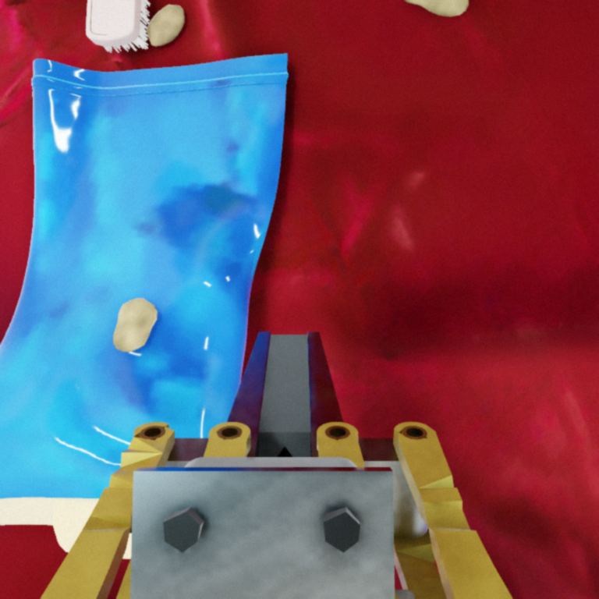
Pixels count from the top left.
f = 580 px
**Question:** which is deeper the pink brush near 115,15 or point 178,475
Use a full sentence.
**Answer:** Between point 178,475 and the pink brush near 115,15, the one that lies farther from the camera is the pink brush near 115,15.

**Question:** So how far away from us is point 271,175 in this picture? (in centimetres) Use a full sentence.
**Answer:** Point 271,175 is at a depth of 32.5 cm.

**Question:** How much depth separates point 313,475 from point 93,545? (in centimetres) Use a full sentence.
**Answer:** The distance from the camera to point 93,545 minus the distance to point 313,475 comes out to 4.2 cm.

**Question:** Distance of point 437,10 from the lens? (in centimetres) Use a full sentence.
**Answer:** In this image, the depth of point 437,10 is roughly 32.4 cm.

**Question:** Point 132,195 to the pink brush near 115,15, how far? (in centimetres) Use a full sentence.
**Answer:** From point 132,195 to the pink brush near 115,15 it is 11.8 cm.

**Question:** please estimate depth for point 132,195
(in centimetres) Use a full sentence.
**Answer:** Point 132,195 lies at roughly 33.5 cm from the camera.

